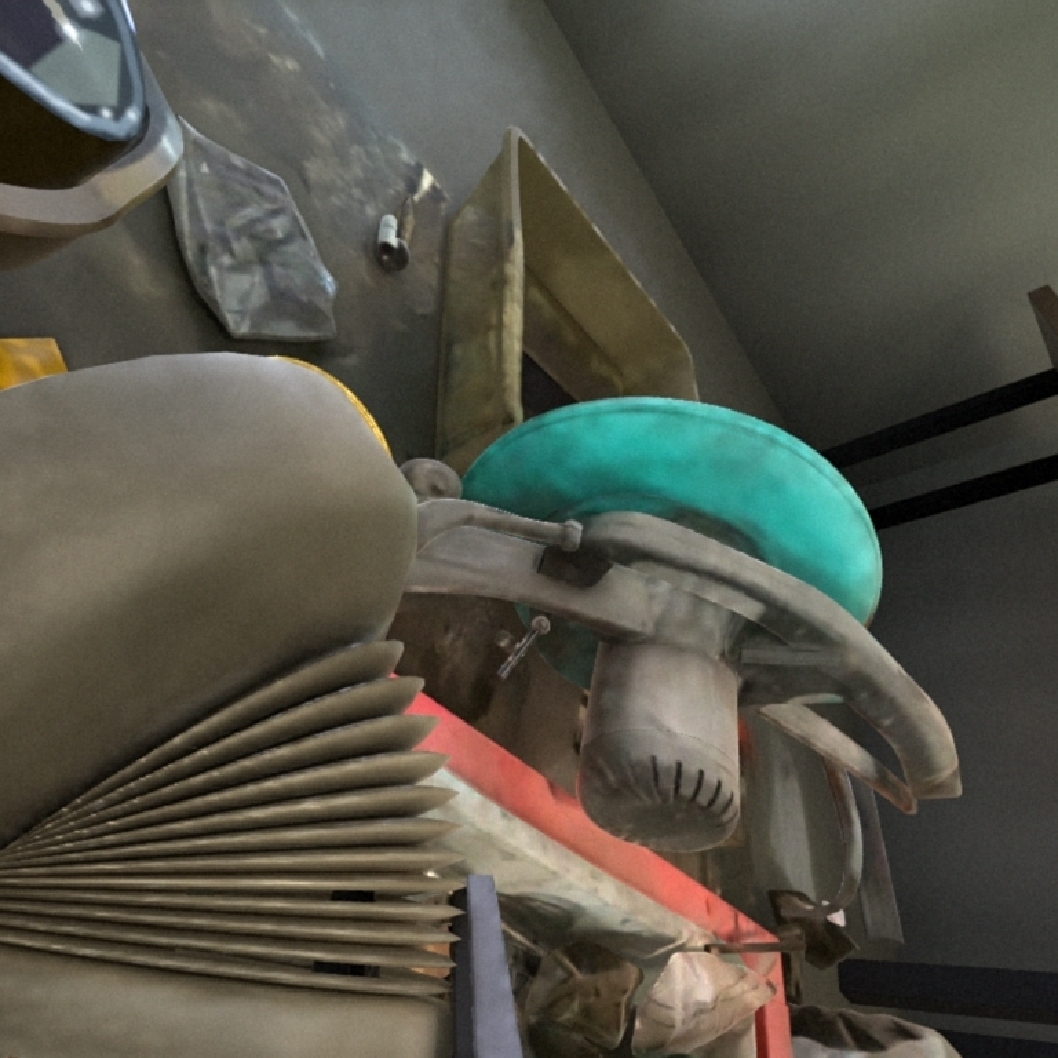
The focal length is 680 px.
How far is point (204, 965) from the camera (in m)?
0.068
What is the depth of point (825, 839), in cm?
150.3
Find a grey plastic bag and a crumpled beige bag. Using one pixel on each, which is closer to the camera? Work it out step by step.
Grey plastic bag: at (261, 266), depth ≈ 72.2 cm
Crumpled beige bag: at (683, 1007), depth ≈ 61.2 cm
Comparison: 61.2 < 72.2
Closer: crumpled beige bag
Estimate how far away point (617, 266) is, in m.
1.218
